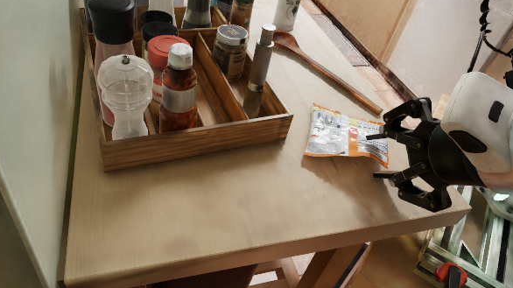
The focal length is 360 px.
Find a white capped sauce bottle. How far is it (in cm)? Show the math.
Position in the image: (172, 112)
Edges: (161, 98), (195, 98)
Size in the image = 195 - 161 = 34 px
Physical size: about 4.1 cm
Distance = focal length * physical size / size in the image = 360 * 4.1 / 34 = 43.4 cm
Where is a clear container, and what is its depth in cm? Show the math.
Position in the image: (131, 95)
Edges: (102, 99), (152, 92)
Size in the image = sqrt((152 - 102)^2 + (99 - 92)^2) = 50 px
Physical size: about 5.7 cm
Distance = focal length * physical size / size in the image = 360 * 5.7 / 50 = 41.0 cm
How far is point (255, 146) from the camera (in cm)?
53.7
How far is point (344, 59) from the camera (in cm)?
78.3
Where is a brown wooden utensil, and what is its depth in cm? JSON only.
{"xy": [286, 43], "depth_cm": 78.5}
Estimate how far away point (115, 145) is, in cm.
43.1
